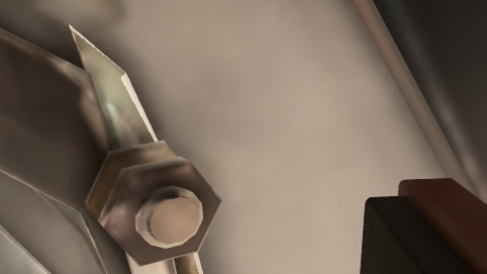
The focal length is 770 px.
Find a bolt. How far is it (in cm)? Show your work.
Pixel: (162, 193)
Opposite edges: (113, 238), (193, 165)
Apparent span = √((193 - 113)² + (238 - 165)²) = 108 px
True span ≈ 1.5 cm
Depth = focal length × true span / apparent span = 770 × 1.5 / 108 = 10.7 cm
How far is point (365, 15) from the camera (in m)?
0.12
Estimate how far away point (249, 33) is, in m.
0.13
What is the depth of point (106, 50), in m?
0.13
